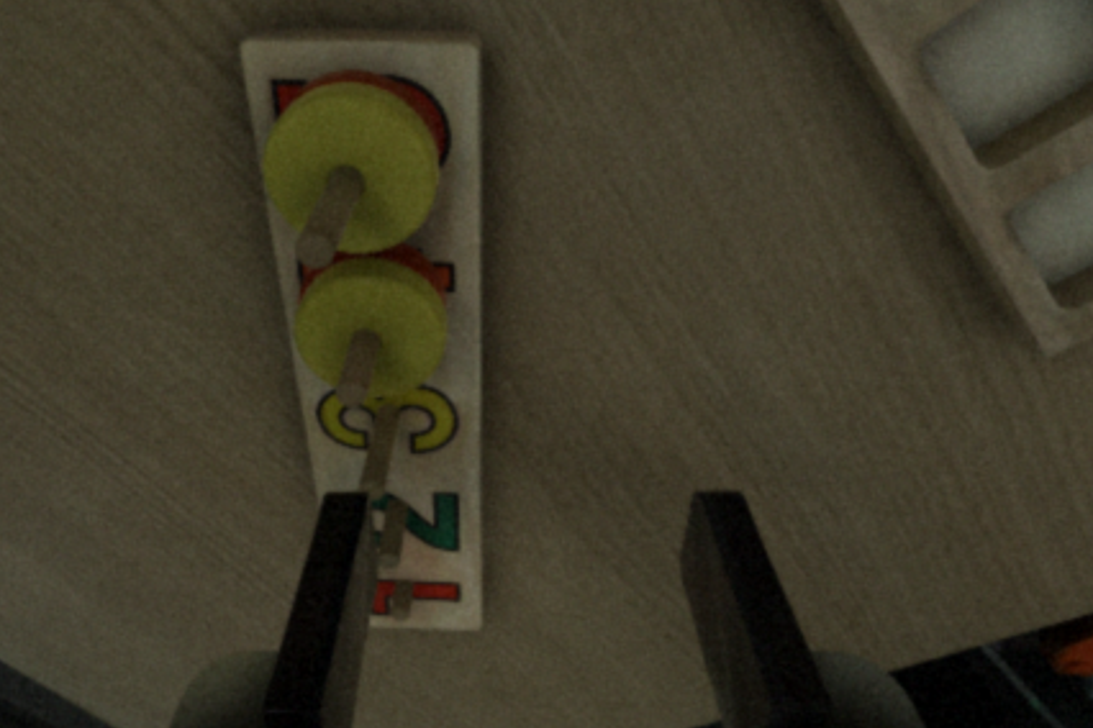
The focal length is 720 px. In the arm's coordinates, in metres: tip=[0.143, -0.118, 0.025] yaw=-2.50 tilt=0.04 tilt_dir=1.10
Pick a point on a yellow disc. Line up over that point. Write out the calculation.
Yellow disc: pixel (347, 139)
Going straight down, the gripper lands at: (526, 257)
Gap right in the image ≈ -0.039 m
Gap up in the image ≈ 0.047 m
Image right, in the arm's axes = (cos(yaw), sin(yaw)) = (cos(-2.50), sin(-2.50)) = (-0.801, -0.598)
Image up, in the arm's axes = (-sin(yaw), cos(yaw)) = (0.598, -0.801)
Move = gap right × image right + gap up × image up = -0.039 × (-0.801, -0.598) + 0.047 × (0.598, -0.801) = (0.059, -0.014) m
Goal = tip + move = (0.143, -0.118) + (0.059, -0.014) = (0.202, -0.132) m
Distance to move = √(0.059² + (-0.014)²) = 0.061 m
Already lined up (within 0.02 m)? 0.061 ≥ 0.02, so no
